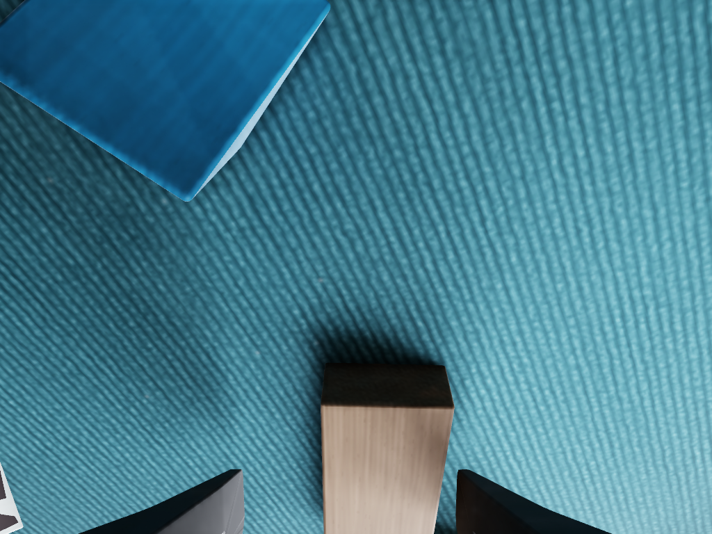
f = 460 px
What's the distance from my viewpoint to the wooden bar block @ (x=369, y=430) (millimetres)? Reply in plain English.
Roughly 96 mm.
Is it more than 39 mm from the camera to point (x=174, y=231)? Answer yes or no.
Yes
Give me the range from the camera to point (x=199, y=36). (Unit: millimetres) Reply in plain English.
I'd say 61 mm.
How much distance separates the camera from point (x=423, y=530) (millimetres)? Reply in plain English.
Roughly 113 mm from the viewpoint.
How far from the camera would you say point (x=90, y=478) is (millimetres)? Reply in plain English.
The depth is 124 mm.
